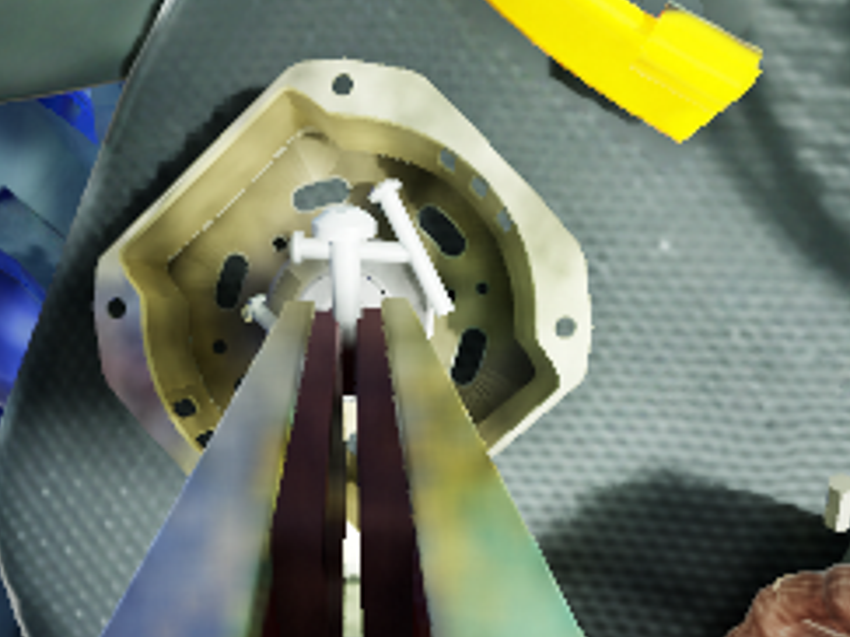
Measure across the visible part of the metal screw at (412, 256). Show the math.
Real span ≈ 3.5 cm
Edge pixels: (380, 182), (438, 314)
Span in the image = √((438 − 380)² + (314 − 182)²) = 144 px
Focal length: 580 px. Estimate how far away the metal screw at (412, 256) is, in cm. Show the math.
Depth = focal length × real span / span in the image = 580 × 3.5 / 144 = 14.1 cm
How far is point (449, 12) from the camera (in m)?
0.15
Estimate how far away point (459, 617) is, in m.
0.03
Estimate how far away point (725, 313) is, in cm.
14.5
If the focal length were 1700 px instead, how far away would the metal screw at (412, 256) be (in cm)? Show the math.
Depth = focal length × real span / span in the image = 1700 × 3.5 / 144 = 41.3 cm
